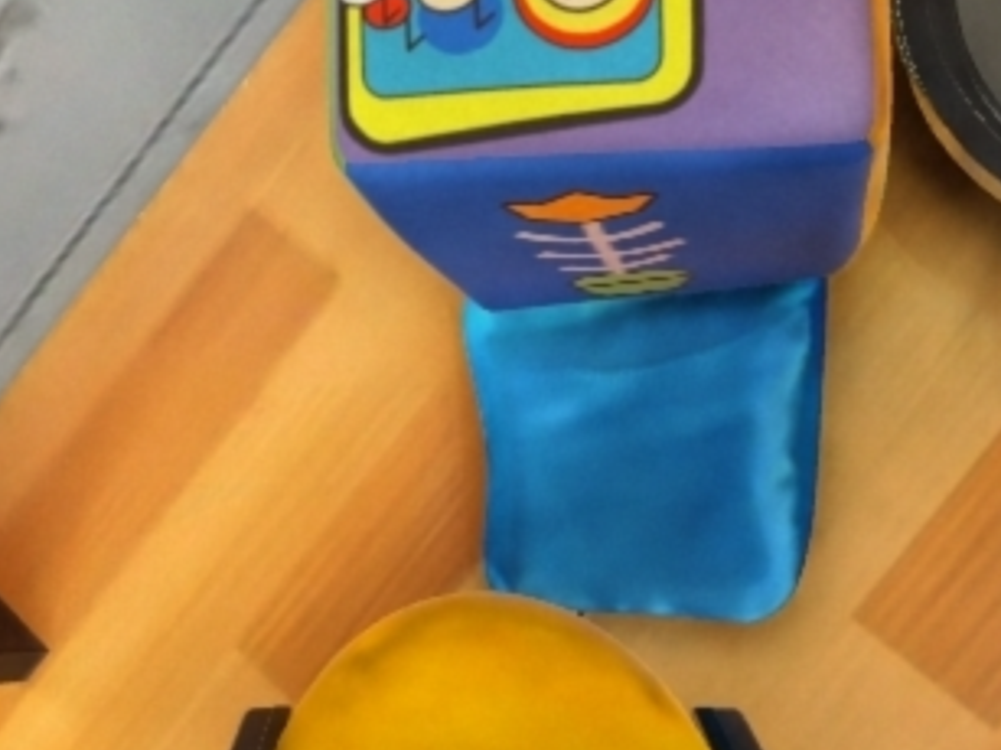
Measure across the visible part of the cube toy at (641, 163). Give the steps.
Physical size ≈ 7.8 cm
Endpoints: (335, 163), (886, 163)
Size in pixels = 886 - 335 = 551 px
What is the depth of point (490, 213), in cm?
19.0
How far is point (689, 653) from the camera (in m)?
0.233
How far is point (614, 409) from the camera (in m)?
0.237
